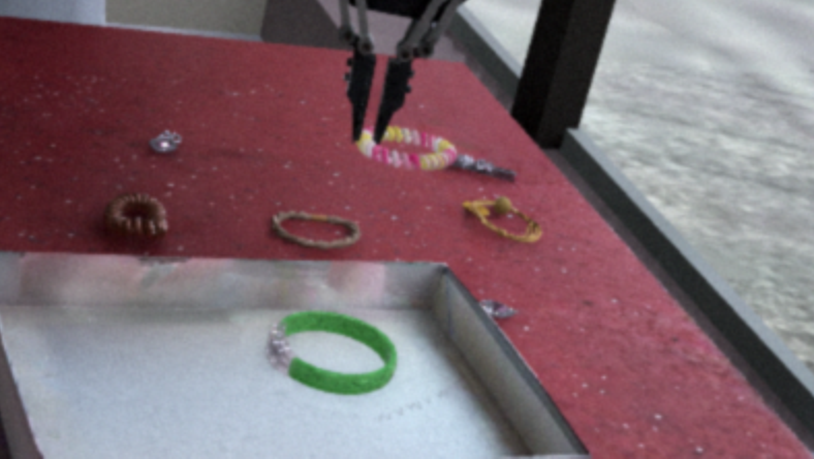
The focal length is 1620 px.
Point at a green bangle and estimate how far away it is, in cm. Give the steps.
Position in the image: (286, 364)
Edges: (268, 340), (396, 365)
Apparent size = sqrt((396 - 268)^2 + (365 - 340)^2) = 130 px
True size ≈ 7.6 cm
Depth = focal length * true size / apparent size = 1620 * 7.6 / 130 = 94.7 cm
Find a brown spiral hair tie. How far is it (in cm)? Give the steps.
Position in the image: (155, 228)
Edges: (103, 211), (164, 218)
Apparent size = sqrt((164 - 103)^2 + (218 - 211)^2) = 61 px
True size ≈ 4.0 cm
Depth = focal length * true size / apparent size = 1620 * 4.0 / 61 = 106.2 cm
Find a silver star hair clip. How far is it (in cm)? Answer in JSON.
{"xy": [476, 166], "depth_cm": 127.4}
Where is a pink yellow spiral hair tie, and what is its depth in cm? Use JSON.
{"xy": [439, 162], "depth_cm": 101.9}
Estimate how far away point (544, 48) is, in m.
2.422
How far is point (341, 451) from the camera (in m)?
0.871
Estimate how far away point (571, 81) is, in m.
2.412
